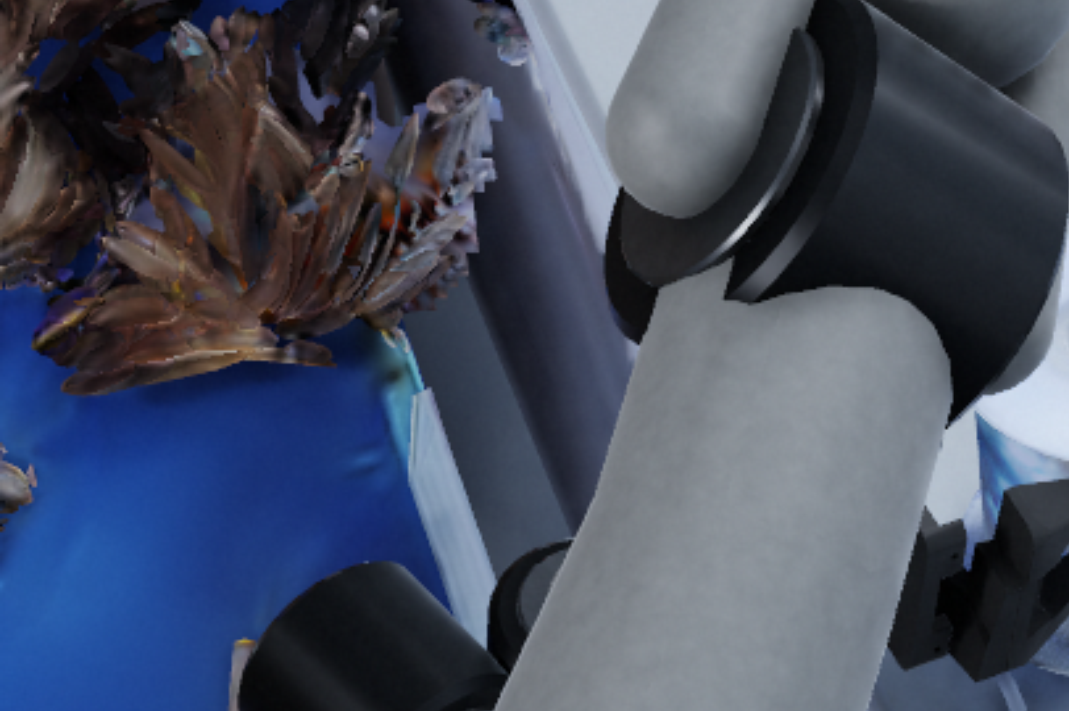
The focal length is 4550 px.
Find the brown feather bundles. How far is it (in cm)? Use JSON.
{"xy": [267, 193], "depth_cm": 179.4}
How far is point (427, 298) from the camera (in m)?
1.812
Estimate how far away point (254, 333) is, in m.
1.762
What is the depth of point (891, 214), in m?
0.942
